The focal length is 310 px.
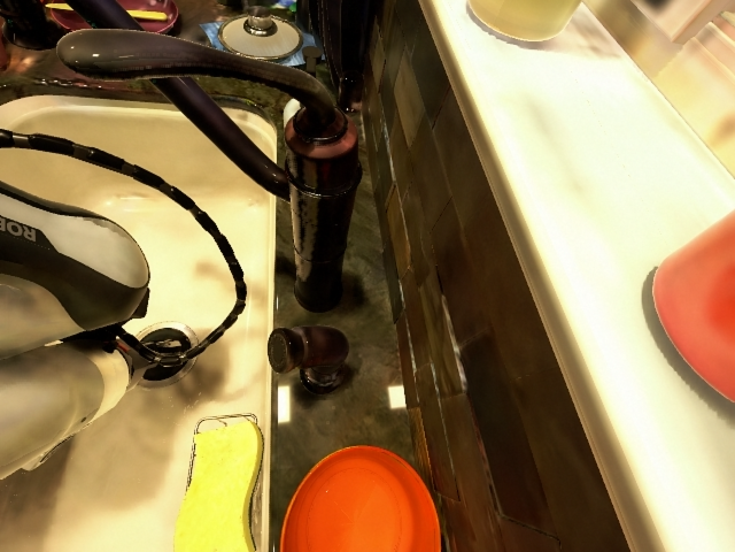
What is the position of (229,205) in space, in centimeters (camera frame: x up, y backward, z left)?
(15.2, -66.8, 29.7)

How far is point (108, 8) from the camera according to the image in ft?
0.592

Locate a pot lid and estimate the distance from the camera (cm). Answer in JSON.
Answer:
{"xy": [271, 43], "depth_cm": 56.6}

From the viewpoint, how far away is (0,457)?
0.203 m

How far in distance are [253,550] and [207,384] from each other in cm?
28.4

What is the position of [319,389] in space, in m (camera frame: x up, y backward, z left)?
(-0.117, -0.322, 0.049)

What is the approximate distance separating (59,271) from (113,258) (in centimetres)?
4.1

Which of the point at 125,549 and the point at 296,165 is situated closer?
the point at 296,165

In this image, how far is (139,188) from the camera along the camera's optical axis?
0.628 metres

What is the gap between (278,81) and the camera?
136mm

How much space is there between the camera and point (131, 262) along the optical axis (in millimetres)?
258

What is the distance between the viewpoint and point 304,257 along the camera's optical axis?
27.8cm

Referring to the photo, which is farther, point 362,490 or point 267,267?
point 267,267

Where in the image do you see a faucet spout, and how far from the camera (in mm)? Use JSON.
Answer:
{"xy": [207, 117], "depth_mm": 213}

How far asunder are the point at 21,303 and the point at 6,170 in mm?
425

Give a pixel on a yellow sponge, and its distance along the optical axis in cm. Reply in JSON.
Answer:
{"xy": [234, 447], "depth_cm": 33.7}

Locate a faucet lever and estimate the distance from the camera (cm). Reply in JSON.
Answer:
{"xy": [98, 58], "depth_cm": 9.2}

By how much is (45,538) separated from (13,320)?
393 millimetres

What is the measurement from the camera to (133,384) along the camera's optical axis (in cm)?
38.8

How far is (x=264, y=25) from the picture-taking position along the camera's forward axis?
1.840ft

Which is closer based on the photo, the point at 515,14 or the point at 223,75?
the point at 223,75
